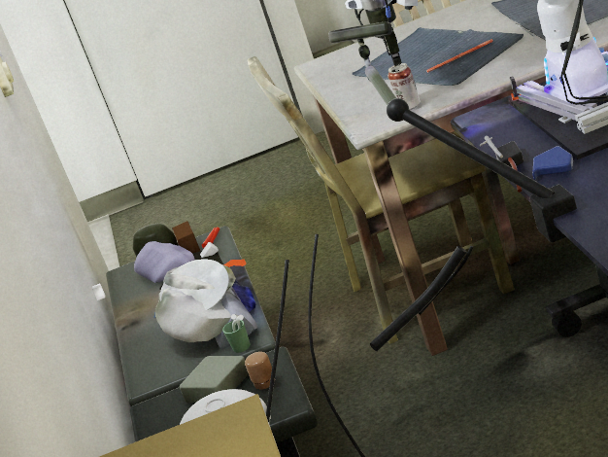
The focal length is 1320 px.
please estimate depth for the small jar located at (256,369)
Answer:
3.21 meters
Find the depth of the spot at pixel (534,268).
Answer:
4.19 meters
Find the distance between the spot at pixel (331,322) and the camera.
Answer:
4.29 meters
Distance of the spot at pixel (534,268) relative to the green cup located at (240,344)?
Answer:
1.21 meters
